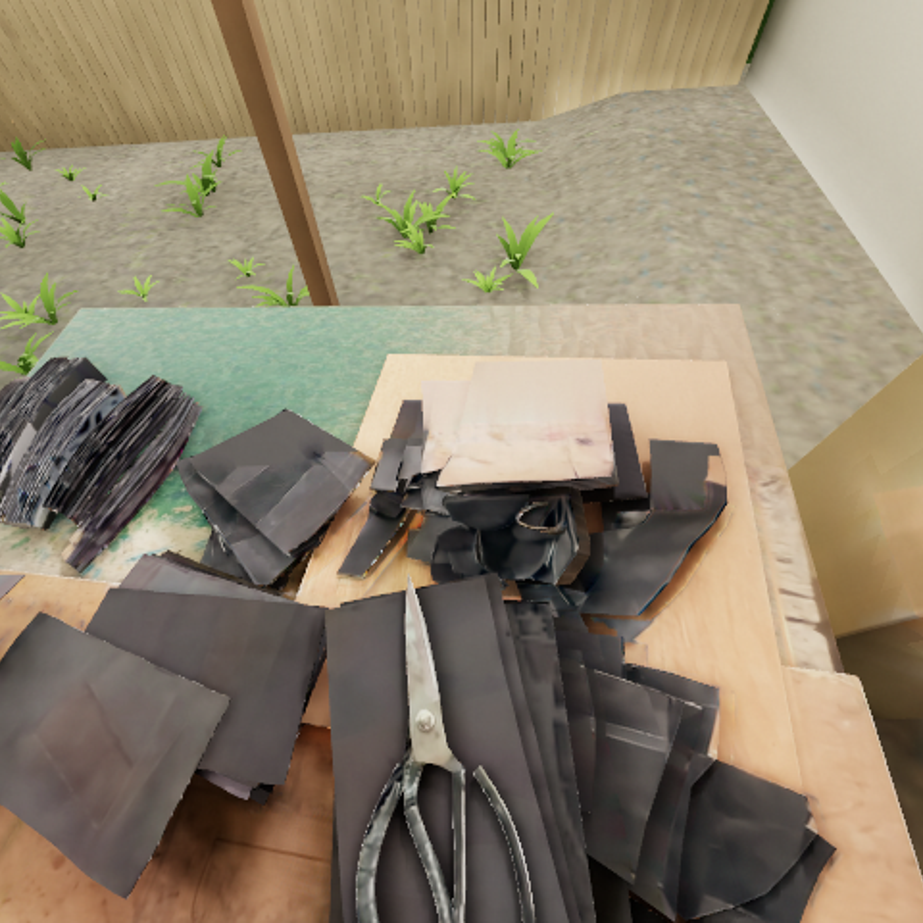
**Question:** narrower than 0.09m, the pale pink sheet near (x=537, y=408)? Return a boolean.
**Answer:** false

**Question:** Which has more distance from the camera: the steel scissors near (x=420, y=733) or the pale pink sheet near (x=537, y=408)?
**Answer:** pale pink sheet

